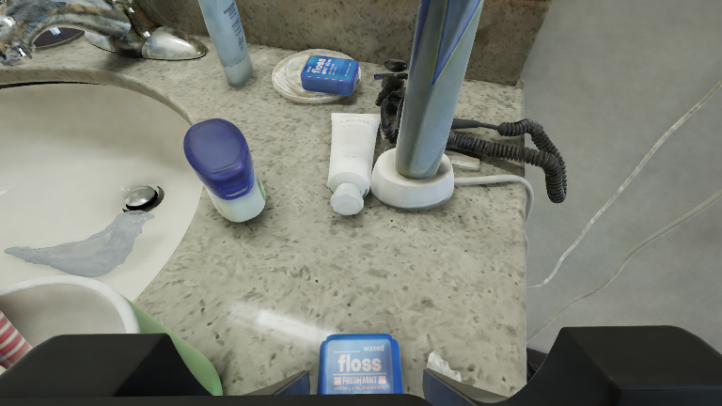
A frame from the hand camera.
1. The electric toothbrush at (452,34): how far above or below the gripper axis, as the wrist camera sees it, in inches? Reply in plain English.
Move 5.8 inches up.
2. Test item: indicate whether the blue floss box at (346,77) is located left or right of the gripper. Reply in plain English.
I'm going with left.
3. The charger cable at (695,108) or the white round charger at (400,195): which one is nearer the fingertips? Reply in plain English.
The nearer one: the white round charger.
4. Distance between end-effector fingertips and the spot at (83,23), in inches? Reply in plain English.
Close to 15.7 inches.
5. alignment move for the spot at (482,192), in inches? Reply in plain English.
Slide 3.6 inches right and 1.9 inches up.
